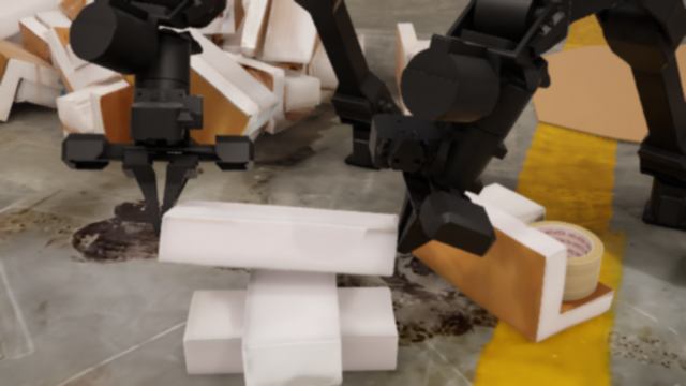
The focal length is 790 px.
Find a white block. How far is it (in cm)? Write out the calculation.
Location: (364, 232)
Opposite edges: (160, 230), (396, 245)
Span in the image = sqrt((396 - 160)**2 + (245 - 230)**2) = 236 px
Real span ~ 22.7 cm
Depth = focal length * real span / span in the image = 790 * 22.7 / 236 = 76.0 cm
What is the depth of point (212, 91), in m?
1.22
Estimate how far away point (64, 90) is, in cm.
154.5
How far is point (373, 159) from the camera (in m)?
0.70
